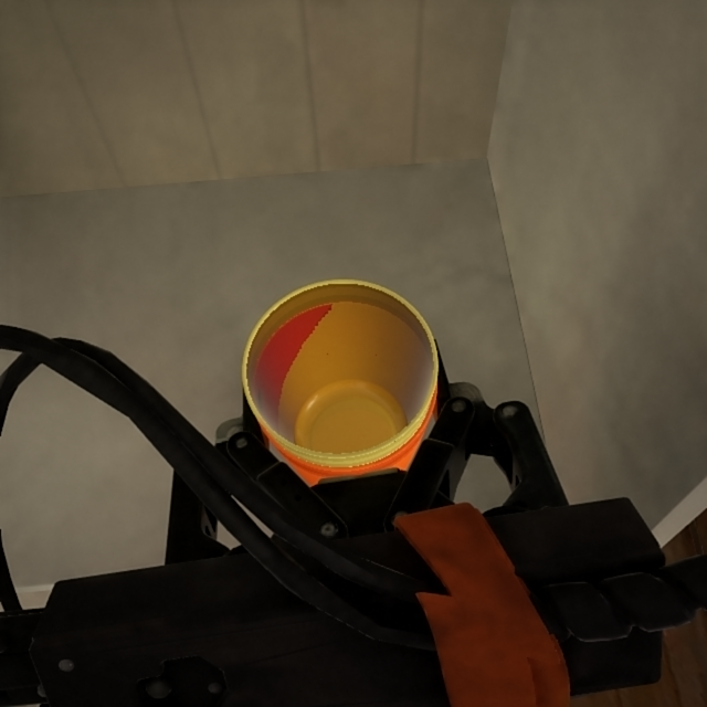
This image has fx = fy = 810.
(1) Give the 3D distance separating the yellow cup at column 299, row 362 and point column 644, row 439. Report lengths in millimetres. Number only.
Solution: 151
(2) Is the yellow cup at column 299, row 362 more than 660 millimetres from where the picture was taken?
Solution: Nope
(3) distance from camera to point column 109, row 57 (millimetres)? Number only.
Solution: 438
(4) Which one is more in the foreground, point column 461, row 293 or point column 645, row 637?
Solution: point column 645, row 637
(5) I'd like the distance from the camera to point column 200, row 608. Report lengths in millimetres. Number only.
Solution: 168
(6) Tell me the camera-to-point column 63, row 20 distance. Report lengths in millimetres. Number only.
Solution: 415
